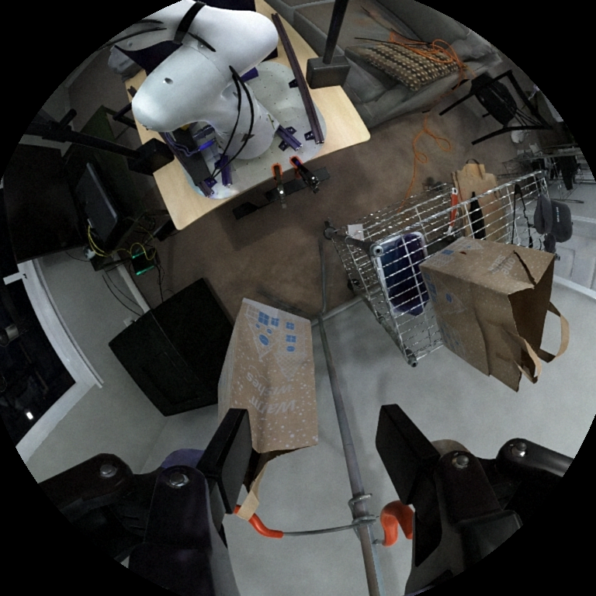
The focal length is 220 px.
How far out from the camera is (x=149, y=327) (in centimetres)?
90.6

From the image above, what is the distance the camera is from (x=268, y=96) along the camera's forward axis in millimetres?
480

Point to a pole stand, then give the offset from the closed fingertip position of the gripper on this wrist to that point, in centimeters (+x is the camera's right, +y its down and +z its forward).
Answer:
(363,529), offset (12.1, 39.7, 16.2)

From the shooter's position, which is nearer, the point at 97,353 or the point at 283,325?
the point at 283,325

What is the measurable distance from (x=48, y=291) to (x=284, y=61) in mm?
1693

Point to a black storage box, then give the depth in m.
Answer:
(187, 359), 0.989 m

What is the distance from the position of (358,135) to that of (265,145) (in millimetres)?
295

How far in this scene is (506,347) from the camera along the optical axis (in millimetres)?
296

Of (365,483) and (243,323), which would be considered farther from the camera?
(365,483)

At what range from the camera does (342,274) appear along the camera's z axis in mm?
1533

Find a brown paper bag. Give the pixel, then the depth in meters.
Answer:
[479, 326], 0.354 meters

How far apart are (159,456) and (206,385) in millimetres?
610

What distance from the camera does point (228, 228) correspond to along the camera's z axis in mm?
1425

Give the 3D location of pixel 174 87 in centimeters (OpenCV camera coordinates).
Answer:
(-15.8, -26.9, 15.5)

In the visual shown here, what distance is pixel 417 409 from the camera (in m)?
0.584

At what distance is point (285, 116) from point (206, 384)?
121.8cm

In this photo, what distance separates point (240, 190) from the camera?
584mm

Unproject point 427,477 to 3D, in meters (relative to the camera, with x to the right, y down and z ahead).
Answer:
(0.033, 0.046, 0.036)

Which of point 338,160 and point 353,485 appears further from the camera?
point 338,160

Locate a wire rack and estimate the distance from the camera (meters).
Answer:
(329, 230), 1.292 meters

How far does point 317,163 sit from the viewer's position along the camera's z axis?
4.219 feet
